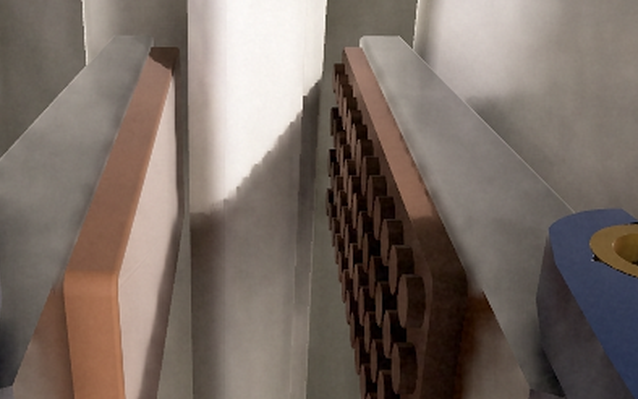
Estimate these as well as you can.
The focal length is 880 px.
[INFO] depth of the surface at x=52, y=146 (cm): 6.4
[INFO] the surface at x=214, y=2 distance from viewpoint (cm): 8.0
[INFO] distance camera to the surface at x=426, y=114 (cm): 7.4
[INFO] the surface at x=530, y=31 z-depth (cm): 8.6
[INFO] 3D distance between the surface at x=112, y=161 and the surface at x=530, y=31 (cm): 4.3
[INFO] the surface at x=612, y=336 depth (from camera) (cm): 3.4
